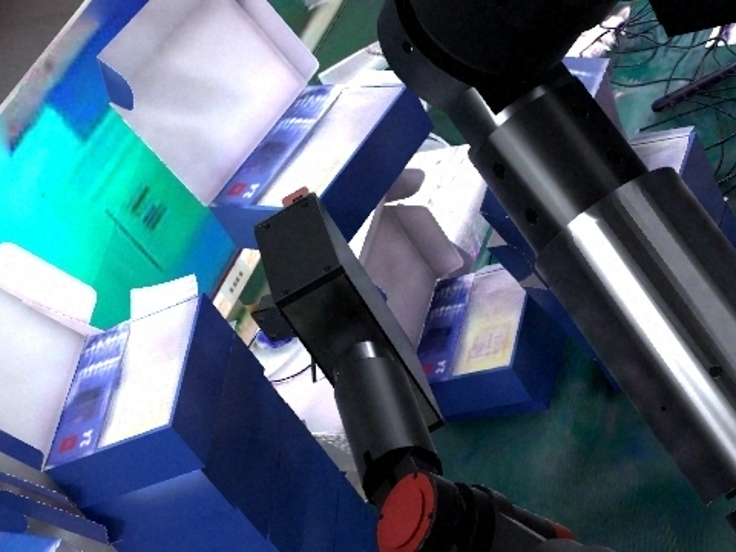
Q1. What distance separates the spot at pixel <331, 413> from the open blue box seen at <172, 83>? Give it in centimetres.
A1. Close to 40.7 cm.

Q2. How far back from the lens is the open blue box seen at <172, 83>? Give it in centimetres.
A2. Looks like 99.3 cm.

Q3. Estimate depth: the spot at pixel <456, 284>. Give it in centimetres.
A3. I'd say 129.3 cm.

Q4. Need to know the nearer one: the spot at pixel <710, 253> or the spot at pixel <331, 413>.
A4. Should be the spot at pixel <710, 253>.

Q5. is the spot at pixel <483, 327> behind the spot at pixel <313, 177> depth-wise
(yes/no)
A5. Yes.

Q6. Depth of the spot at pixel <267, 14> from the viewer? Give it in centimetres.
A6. The spot at pixel <267, 14> sits about 101.8 cm away.

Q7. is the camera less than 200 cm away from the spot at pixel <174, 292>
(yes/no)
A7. Yes.

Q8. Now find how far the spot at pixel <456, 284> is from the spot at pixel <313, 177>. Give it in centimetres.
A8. Estimated: 36.0 cm.

